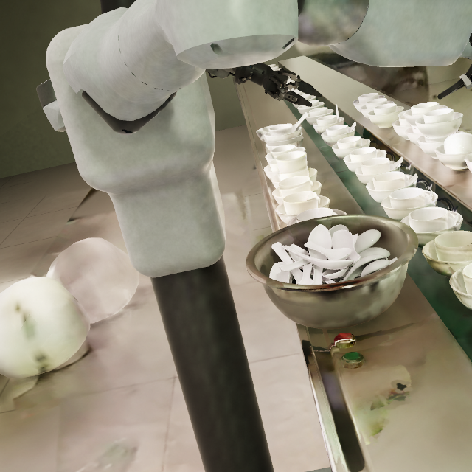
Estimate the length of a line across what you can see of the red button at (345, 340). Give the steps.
True size ≈ 2.9 cm
Opposite edges: (334, 340), (356, 340)
Size in the image = 356 − 334 = 22 px
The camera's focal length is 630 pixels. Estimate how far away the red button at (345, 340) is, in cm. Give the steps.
Depth = focal length × true size ÷ size in the image = 630 × 2.9 ÷ 22 = 83.0 cm
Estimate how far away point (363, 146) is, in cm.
179.8
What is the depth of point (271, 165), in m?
1.606
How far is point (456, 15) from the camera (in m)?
0.562
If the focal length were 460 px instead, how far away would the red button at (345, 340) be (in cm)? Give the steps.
Depth = focal length × true size ÷ size in the image = 460 × 2.9 ÷ 22 = 60.6 cm
